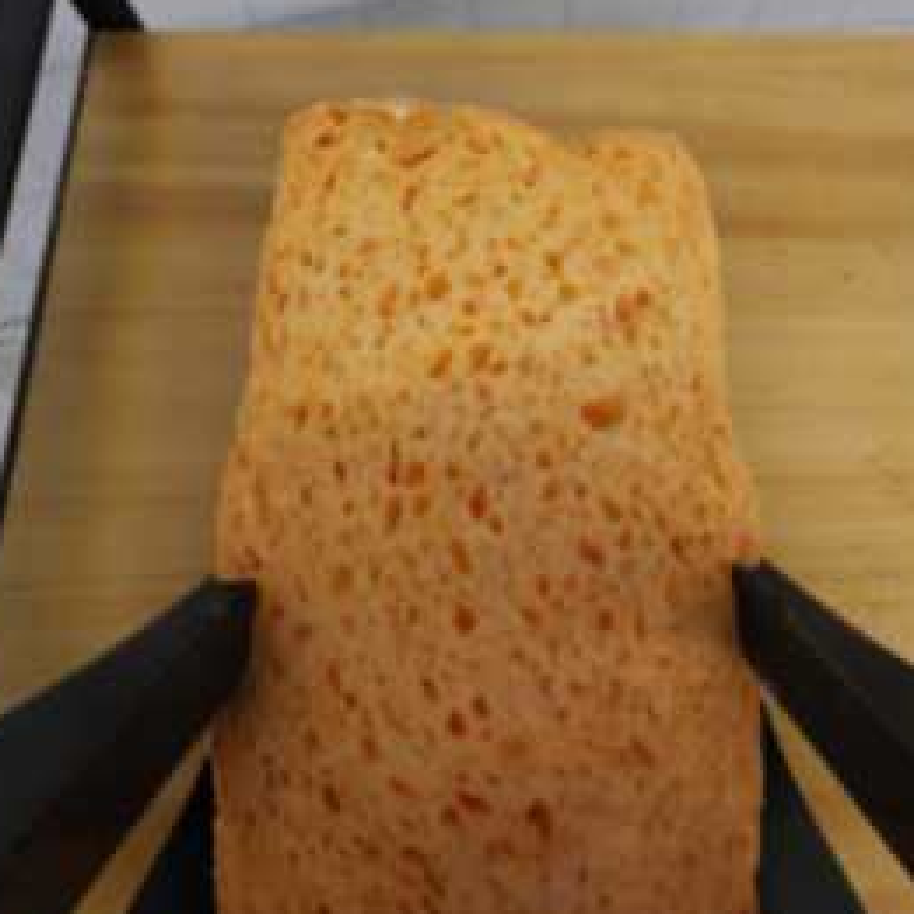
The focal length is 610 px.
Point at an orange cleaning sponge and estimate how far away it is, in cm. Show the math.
Pixel: (537, 397)
Endpoints: (217, 574), (731, 574)
Size in pixels = 731 − 217 = 514 px
Physical size ≈ 6.2 cm
Distance from the camera = focal length × physical size ÷ size in pixels = 610 × 6.2 ÷ 514 = 7.4 cm
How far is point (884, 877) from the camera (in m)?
0.10
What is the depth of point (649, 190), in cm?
8.2
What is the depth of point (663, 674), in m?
0.07
